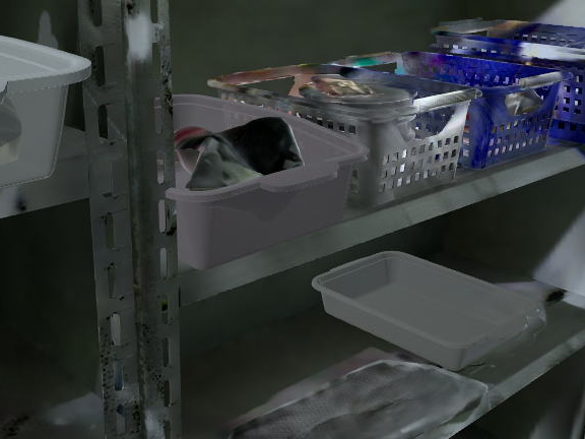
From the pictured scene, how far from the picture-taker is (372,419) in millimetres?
1021

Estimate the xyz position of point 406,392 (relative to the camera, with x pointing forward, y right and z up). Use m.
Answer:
(1.091, 0.157, -0.239)

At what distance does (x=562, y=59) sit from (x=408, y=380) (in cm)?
49.0

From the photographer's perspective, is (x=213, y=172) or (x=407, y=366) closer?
(x=213, y=172)

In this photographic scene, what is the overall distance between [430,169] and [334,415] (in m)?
0.34

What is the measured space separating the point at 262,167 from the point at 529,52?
1.797ft

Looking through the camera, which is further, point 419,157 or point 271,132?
point 419,157

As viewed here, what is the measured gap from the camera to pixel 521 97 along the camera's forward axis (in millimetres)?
1046

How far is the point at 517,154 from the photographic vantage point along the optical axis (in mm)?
1031

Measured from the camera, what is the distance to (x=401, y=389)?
1.10 meters

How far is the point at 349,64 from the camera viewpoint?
3.775ft

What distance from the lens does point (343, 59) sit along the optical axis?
1148 mm

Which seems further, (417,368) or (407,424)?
(417,368)

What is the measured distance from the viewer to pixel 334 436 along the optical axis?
38.20 inches

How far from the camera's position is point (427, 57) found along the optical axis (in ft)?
3.99

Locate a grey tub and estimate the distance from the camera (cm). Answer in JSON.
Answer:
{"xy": [443, 311], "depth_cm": 134.3}

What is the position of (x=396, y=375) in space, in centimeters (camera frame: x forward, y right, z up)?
(112.1, 14.7, -22.1)

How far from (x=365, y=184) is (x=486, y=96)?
0.22 meters
